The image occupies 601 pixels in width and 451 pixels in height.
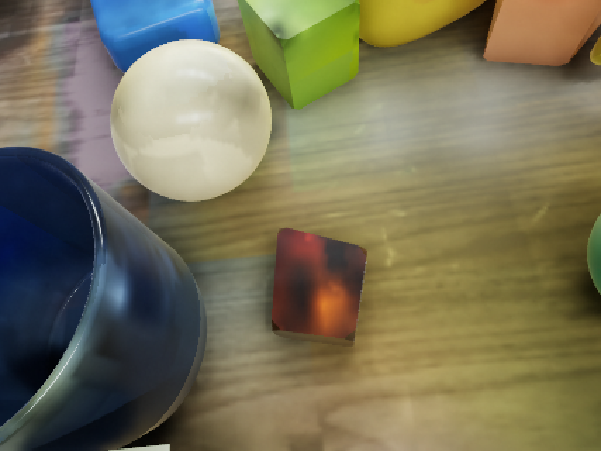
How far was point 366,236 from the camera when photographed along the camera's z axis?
22.6 centimetres

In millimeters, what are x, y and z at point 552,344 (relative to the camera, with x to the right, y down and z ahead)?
(104, 49, 199)

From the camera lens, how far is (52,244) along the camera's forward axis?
0.194m

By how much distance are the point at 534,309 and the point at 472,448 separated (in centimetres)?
6.4

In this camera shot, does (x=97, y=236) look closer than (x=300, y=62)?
Yes

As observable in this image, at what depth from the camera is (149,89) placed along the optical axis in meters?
0.184

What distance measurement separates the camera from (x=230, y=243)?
23.1cm

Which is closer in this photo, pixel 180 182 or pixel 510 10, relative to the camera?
pixel 180 182

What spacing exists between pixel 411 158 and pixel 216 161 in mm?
103

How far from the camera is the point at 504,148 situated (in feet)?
0.779

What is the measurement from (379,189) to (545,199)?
0.076 meters

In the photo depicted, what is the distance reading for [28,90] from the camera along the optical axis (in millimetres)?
285

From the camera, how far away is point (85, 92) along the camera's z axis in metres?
0.280

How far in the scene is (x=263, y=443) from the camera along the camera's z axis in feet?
0.637

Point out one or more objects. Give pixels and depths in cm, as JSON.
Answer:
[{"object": "dark red block", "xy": [314, 298], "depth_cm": 19.5}, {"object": "cream ball", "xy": [190, 126], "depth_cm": 18.3}]

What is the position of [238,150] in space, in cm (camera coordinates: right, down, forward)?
(-2.6, -3.2, 19.7)

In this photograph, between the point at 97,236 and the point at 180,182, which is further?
the point at 180,182

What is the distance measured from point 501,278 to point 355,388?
0.265 ft
